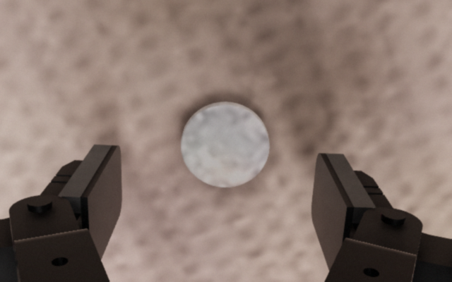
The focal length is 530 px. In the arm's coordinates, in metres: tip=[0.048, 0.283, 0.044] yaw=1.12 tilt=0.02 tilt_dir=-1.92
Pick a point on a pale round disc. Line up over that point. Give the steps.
Pale round disc: pixel (232, 156)
Going straight down, the gripper lands at: (218, 163)
Offset right in the image ~ 0.004 m
Offset up in the image ~ 0.003 m
Image right, in the arm's axes = (cos(yaw), sin(yaw)) = (cos(1.12), sin(1.12)) = (0.436, 0.900)
Image up, in the arm's axes = (-sin(yaw), cos(yaw)) = (-0.900, 0.436)
Move = offset right * image right + offset up * image up = 0.004 * (0.436, 0.900) + 0.003 * (-0.900, 0.436) = (-0.001, 0.005) m
Goal = tip + move = (0.048, 0.283) + (-0.001, 0.005) = (0.047, 0.288) m
Distance to move = sqrt((-0.001)**2 + 0.005**2) = 0.005 m
Lined up before the move (within 0.02 m)? 0.005 < 0.02, so yes
